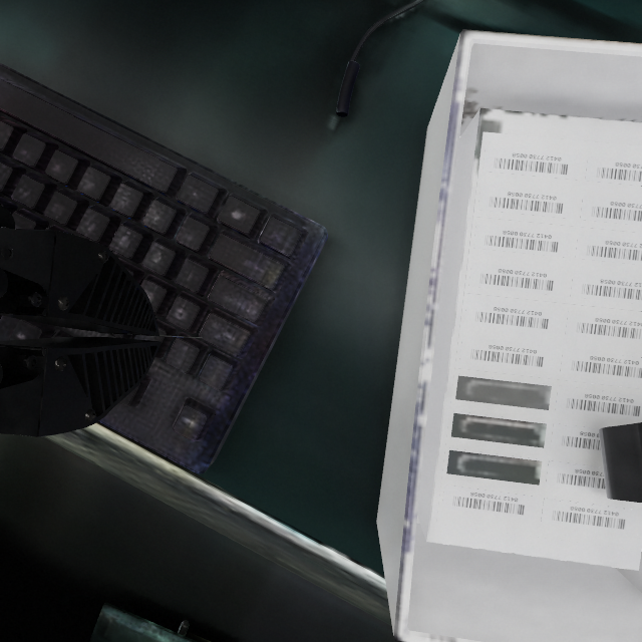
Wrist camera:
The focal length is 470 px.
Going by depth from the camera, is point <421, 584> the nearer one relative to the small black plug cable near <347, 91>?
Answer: Yes
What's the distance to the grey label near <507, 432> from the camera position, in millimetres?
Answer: Around 203 mm
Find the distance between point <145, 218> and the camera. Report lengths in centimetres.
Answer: Around 23.7 cm
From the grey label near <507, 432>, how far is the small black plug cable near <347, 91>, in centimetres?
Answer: Around 18.7 cm
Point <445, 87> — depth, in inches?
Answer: Around 7.4 in
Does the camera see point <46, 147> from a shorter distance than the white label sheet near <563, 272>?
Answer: No
